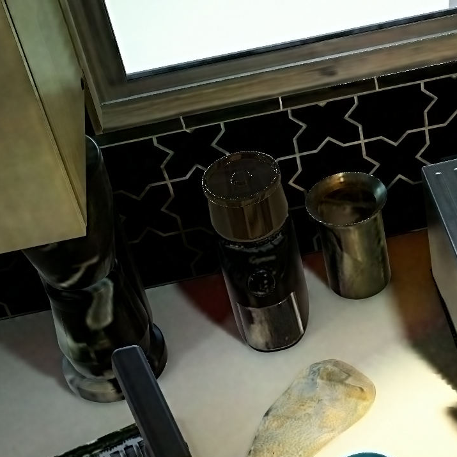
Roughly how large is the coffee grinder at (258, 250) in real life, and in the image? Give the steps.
Real size ≈ 32.2 cm
Edge pixels: (235, 152), (282, 350)
Apparent size = √((282 - 235)² + (350 - 152)²) = 204 px
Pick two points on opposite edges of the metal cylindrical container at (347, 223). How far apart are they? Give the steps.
Real size ≈ 20.9 cm
Edge pixels: (345, 172), (350, 299)
Apparent size = √((350 - 345)² + (299 - 172)²) = 127 px
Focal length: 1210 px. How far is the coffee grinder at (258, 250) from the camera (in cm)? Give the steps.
Depth = focal length · real size / apparent size = 1210 · 32.2 / 204 = 191.0 cm
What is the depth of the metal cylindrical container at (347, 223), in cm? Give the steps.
Depth = focal length · real size / apparent size = 1210 · 20.9 / 127 = 199.1 cm
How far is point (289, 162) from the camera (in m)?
1.977
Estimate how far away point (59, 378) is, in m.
1.966
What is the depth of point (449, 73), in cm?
191.6
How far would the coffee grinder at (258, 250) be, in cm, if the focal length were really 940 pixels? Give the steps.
Depth = focal length · real size / apparent size = 940 · 32.2 / 204 = 148.4 cm
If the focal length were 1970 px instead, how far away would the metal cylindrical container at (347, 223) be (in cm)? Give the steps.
Depth = focal length · real size / apparent size = 1970 · 20.9 / 127 = 324.2 cm
